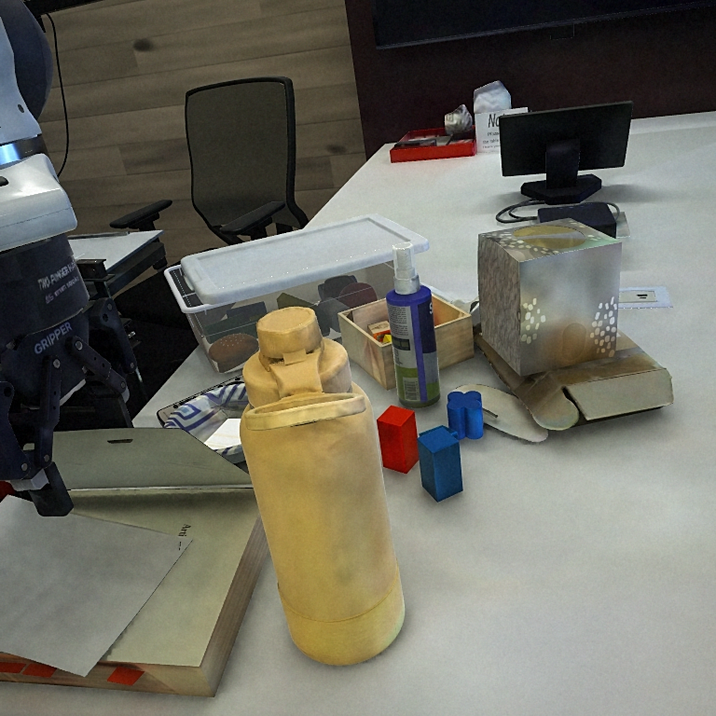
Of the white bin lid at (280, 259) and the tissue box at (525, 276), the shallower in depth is the tissue box.
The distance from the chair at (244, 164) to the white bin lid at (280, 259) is 55.9 in.
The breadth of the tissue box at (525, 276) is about 6.0 in.
